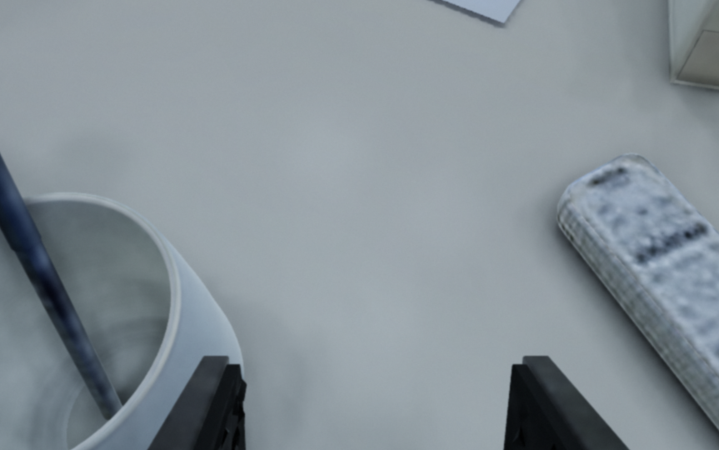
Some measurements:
[request] Relative to the camera, is the thin dark pen at pixel x=27, y=246 nearer than the spot at pixel x=582, y=210? Reply YES or NO.
[reply] YES
[request] From this vantage point, how far off is the spot at pixel x=92, y=379? (in millimeters) Digits only.
[reply] 205
[request] Which of the spot at pixel x=517, y=428 and the spot at pixel x=139, y=396 is the camera farther from?
[reply] spot at pixel x=139, y=396
